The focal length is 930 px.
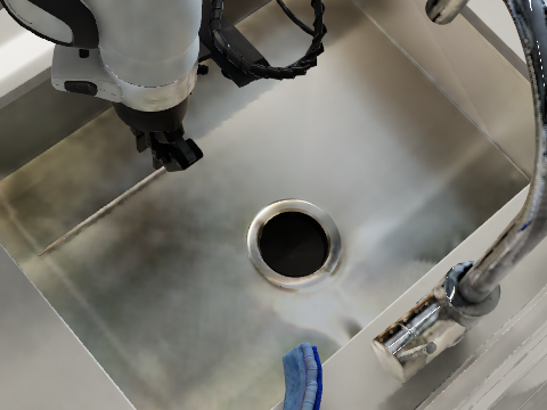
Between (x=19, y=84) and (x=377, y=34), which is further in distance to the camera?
(x=377, y=34)

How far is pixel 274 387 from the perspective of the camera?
1.037 meters

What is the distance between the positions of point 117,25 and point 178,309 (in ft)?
1.345

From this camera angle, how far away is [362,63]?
3.973 feet

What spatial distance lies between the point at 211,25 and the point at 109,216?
1.010ft

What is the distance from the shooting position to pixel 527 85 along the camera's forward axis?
1068 mm

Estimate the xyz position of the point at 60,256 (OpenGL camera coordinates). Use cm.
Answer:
(-24.1, -5.9, -106.6)

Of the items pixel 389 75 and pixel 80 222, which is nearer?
pixel 80 222

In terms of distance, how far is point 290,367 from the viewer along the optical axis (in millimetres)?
852

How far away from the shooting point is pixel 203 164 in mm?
1131

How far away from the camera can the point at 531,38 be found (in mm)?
594

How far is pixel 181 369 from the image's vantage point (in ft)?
3.391

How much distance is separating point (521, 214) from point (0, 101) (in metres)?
0.556

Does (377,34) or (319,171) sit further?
(377,34)

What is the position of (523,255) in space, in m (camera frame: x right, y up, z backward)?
(0.187, -0.038, -0.691)

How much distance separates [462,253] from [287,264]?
0.257 m

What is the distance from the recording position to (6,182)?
109.1 centimetres

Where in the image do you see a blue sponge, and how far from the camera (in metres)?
(307, 377), 0.808 metres
